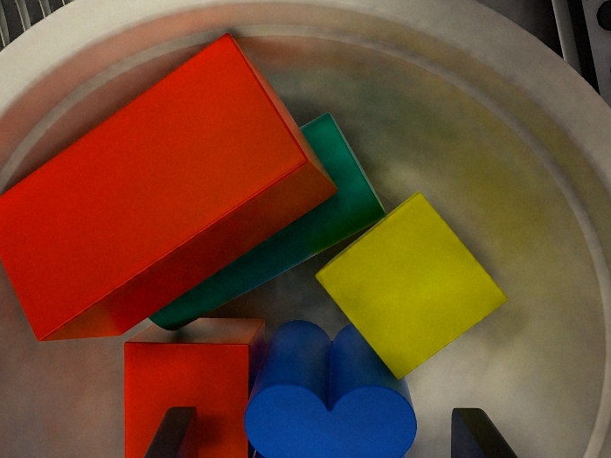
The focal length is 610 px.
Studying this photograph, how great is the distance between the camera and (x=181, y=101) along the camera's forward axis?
11.0cm

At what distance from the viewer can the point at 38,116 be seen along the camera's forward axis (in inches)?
4.51

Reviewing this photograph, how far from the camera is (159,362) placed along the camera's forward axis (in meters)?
0.140

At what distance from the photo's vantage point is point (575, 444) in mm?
128

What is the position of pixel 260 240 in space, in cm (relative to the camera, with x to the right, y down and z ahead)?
(-1.0, 0.3, 13.0)

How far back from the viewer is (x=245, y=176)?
0.105 metres

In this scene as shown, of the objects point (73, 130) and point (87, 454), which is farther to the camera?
point (87, 454)

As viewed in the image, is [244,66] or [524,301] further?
[524,301]

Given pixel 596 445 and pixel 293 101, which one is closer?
pixel 596 445

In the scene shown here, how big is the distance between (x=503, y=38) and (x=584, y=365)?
0.231ft

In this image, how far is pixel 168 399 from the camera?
0.461ft

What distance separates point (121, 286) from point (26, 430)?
2.29 inches

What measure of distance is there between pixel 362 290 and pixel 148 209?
5.0cm

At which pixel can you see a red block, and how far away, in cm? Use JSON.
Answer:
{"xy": [162, 202], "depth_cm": 10.8}

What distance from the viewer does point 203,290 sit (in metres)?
0.140

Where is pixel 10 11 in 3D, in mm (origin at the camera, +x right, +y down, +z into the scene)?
(-78, -57, 160)

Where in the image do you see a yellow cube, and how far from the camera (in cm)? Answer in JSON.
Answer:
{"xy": [412, 299], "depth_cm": 13.2}

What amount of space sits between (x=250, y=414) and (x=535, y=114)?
0.268 feet

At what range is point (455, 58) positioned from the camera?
0.105 meters
